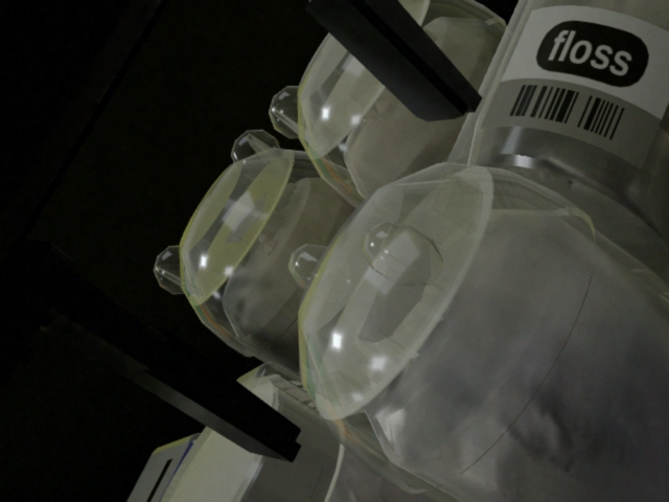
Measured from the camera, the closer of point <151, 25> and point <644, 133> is point <151, 25>.
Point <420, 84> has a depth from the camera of 368 mm.
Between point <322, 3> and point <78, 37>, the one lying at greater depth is point <322, 3>.
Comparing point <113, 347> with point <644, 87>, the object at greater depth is point <644, 87>.
